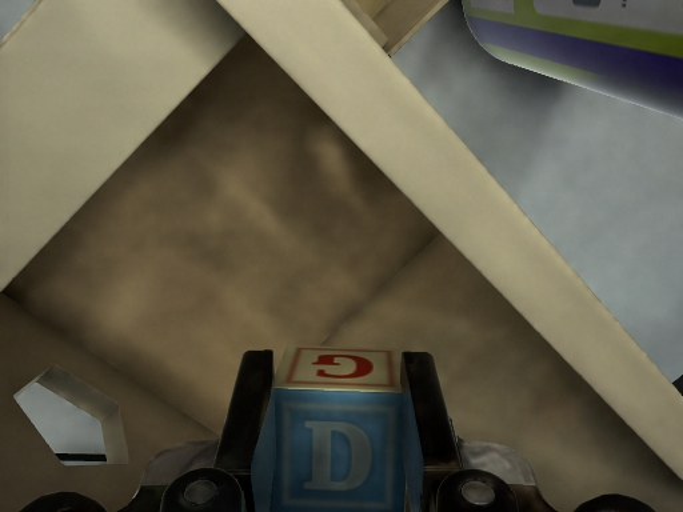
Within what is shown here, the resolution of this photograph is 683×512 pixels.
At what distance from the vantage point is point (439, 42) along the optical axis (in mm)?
215

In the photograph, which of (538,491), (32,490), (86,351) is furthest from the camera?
(86,351)

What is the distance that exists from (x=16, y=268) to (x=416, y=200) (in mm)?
55

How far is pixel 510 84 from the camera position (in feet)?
0.74

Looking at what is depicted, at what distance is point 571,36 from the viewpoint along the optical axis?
0.489ft

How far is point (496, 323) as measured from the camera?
0.18m

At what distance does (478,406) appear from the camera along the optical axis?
0.554ft

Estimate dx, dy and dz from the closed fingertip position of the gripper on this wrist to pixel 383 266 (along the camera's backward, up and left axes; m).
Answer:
(-0.097, 0.025, -0.016)

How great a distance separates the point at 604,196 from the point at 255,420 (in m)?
0.19

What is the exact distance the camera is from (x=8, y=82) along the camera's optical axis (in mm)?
78

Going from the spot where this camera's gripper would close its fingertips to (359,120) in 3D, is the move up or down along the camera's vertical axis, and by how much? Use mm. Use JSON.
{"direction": "up", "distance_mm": 44}

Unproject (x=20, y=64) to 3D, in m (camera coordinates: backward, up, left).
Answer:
(-0.078, 0.023, 0.039)

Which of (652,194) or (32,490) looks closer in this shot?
(32,490)

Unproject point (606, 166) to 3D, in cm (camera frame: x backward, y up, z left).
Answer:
(-24.7, 3.5, -10.2)

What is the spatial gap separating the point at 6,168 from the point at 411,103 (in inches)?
2.04

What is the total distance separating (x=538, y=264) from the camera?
0.09 metres

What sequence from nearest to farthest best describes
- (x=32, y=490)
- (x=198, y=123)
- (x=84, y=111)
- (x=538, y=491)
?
(x=84, y=111)
(x=538, y=491)
(x=32, y=490)
(x=198, y=123)

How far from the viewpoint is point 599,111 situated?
237 mm

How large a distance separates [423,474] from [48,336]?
159mm

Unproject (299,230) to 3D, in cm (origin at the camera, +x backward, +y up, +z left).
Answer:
(-22.6, 0.9, 1.5)

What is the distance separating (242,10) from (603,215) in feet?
0.73

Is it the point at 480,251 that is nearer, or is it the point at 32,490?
the point at 480,251

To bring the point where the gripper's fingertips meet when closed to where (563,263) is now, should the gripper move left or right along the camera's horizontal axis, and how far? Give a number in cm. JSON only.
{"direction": "right", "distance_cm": 3.1}

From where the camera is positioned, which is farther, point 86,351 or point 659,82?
point 86,351

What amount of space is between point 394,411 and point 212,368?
12.2 cm

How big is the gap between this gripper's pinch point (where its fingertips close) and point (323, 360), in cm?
1.3

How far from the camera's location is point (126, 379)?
234 millimetres
